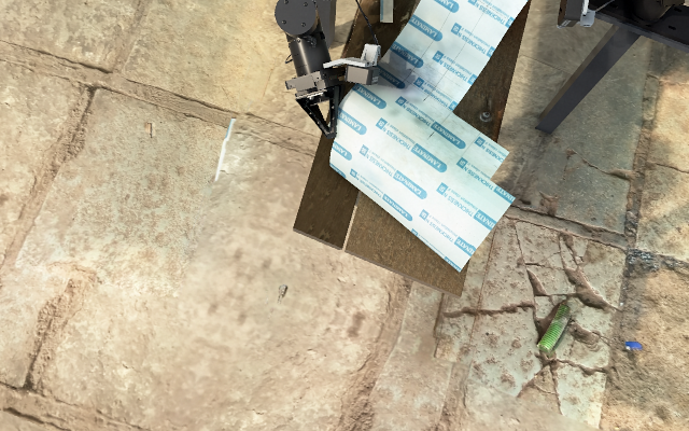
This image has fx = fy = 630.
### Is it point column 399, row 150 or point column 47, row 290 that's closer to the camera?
Point column 399, row 150

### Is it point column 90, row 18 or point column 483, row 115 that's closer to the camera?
Point column 483, row 115

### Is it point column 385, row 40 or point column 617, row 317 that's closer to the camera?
Point column 385, row 40

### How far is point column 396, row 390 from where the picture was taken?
Around 1.44 m

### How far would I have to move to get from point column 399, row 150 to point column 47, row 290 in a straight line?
Around 0.99 m

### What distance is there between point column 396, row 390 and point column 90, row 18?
Around 1.26 m

